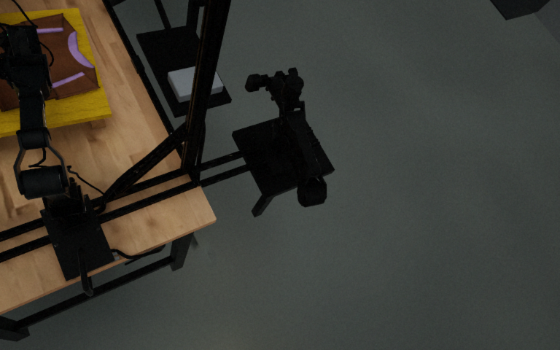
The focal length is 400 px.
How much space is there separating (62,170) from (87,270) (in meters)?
0.403

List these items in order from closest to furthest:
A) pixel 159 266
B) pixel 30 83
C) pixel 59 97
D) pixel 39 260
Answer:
pixel 30 83 → pixel 39 260 → pixel 59 97 → pixel 159 266

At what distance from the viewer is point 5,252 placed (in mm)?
1027

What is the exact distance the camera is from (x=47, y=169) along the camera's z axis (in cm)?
75.1

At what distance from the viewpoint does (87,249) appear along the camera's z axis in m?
1.081

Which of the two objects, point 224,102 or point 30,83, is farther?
point 224,102

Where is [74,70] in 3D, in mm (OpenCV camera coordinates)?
(-623, -318, 1201)

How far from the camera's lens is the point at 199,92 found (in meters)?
0.898

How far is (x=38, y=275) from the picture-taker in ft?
3.426

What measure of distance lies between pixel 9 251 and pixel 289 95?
876 millimetres

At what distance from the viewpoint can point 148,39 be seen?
1.475 meters

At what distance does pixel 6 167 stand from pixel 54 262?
32.0cm

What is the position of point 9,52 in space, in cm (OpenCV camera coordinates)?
(-60.1, -27.1, 87.8)

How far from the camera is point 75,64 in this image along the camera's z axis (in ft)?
3.970

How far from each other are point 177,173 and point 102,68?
18.58 inches

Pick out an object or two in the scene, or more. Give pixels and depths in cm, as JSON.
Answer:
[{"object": "board", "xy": [80, 110], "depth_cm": 115.8}]

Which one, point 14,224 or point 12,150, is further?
point 12,150

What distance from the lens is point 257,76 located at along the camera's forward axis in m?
1.261
